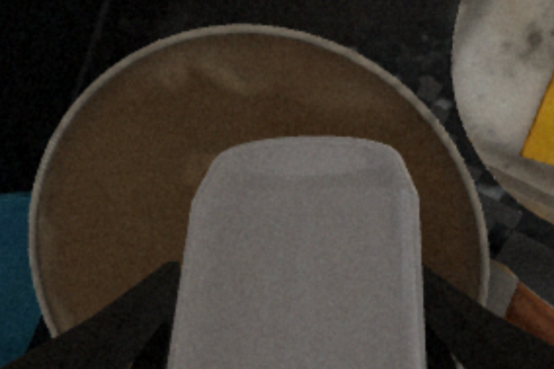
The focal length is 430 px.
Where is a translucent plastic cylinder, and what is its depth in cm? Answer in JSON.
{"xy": [307, 213], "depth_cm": 8.5}
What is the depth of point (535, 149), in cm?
36.8
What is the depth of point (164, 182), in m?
0.161
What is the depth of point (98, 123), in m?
0.160
